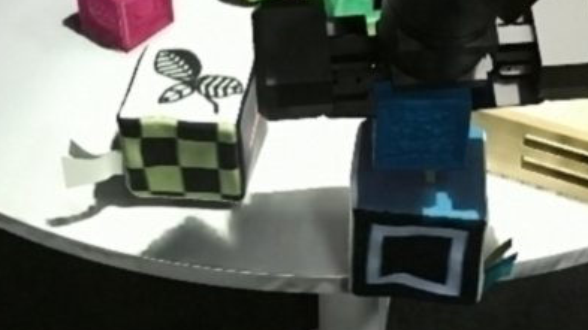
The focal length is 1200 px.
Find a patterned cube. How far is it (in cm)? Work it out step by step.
Position in the image: (403, 242)
Endpoints: (350, 208), (489, 217)
Size in pixels = √((489 - 350)² + (217 - 208)²) = 139 px
Real size ≈ 8.0 cm
Depth = focal length · real size / size in pixels = 1200 · 8.0 / 139 = 69.1 cm
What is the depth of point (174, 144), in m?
0.770
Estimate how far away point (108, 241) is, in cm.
78.4
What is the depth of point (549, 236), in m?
0.782
